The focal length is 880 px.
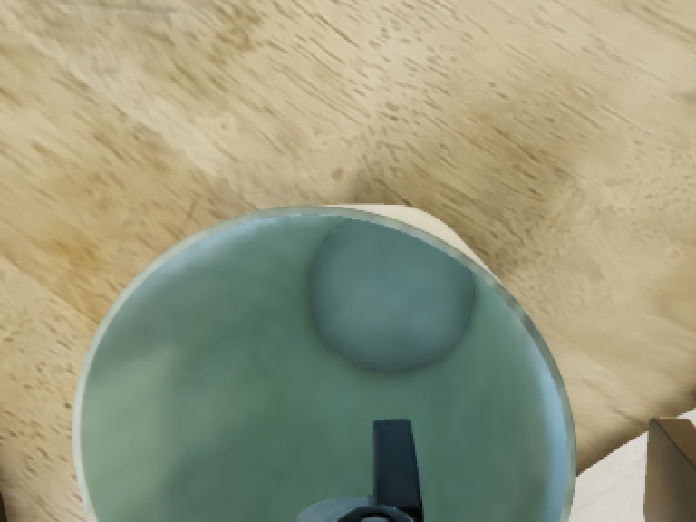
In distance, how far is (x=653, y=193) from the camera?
26.1 cm

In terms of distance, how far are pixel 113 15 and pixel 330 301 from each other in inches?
4.36

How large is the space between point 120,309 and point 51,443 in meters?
0.173

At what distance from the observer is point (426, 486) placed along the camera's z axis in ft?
0.698

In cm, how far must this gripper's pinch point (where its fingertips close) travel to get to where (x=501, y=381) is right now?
4.8

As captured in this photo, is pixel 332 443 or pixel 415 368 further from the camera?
pixel 415 368

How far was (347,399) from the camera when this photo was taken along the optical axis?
26.0cm

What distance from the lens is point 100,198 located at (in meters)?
0.287

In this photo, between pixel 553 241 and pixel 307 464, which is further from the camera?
pixel 553 241

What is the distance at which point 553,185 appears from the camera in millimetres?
265

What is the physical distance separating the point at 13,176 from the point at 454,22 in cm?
14.9

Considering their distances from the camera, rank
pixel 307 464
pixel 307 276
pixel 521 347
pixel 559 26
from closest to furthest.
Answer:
pixel 521 347
pixel 307 464
pixel 559 26
pixel 307 276

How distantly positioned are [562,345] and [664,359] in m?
0.032

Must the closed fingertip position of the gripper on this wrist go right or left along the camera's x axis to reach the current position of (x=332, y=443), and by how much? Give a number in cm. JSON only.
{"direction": "left", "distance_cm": 3.8}

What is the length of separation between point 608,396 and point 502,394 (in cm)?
8.0

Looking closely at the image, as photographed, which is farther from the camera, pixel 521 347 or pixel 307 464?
pixel 307 464

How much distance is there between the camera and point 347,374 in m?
0.274

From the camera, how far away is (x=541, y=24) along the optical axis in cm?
25.6

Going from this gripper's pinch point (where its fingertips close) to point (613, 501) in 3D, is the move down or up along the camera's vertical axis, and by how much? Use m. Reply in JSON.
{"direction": "down", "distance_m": 0.034}

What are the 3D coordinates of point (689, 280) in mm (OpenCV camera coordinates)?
(104, 6, 264)

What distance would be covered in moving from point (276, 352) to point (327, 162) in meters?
0.063

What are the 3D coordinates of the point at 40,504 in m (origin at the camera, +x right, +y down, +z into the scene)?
(-0.107, 0.085, 0.312)

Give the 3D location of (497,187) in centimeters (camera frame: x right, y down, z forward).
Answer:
(4.6, -2.2, 26.7)

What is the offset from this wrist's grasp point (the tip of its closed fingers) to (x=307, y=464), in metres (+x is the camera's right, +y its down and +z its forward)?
(-0.044, 0.013, 0.058)

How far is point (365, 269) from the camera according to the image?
0.901 ft

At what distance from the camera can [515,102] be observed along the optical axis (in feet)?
0.858

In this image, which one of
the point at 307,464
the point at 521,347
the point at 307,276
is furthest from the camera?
the point at 307,276
